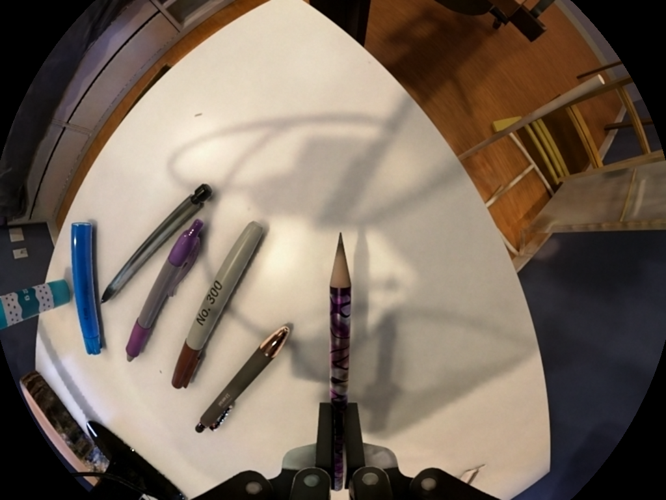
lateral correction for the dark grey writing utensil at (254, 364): Left
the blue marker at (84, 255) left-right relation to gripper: Left
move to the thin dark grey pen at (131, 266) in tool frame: Left: 13.5cm / up: 6.6cm / forward: 3.0cm
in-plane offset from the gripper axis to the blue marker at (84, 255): Left: 19.8cm / up: 7.3cm
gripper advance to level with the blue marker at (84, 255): 2.8cm
